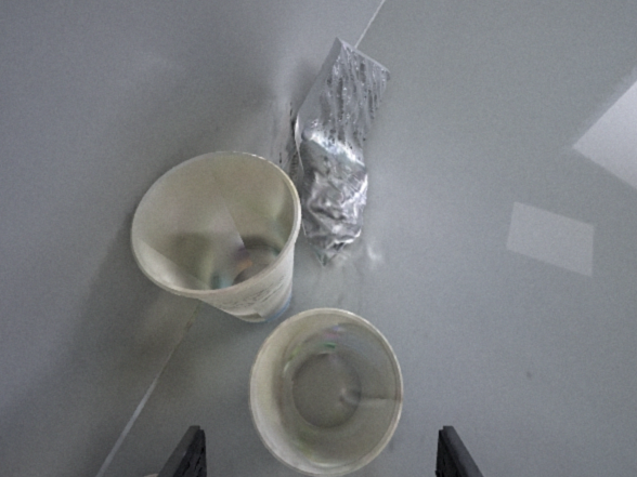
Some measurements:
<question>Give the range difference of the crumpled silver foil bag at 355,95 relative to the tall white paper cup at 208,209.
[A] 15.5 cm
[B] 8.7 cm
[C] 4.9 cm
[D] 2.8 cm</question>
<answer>B</answer>
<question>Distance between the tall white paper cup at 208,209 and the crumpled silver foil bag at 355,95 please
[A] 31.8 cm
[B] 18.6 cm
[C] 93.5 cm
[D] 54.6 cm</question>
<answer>B</answer>
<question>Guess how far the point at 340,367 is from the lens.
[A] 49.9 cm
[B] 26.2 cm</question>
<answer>B</answer>
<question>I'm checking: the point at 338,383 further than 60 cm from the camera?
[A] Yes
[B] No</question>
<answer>B</answer>
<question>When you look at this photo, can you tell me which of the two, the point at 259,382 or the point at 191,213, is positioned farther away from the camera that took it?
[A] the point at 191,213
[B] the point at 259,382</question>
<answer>A</answer>
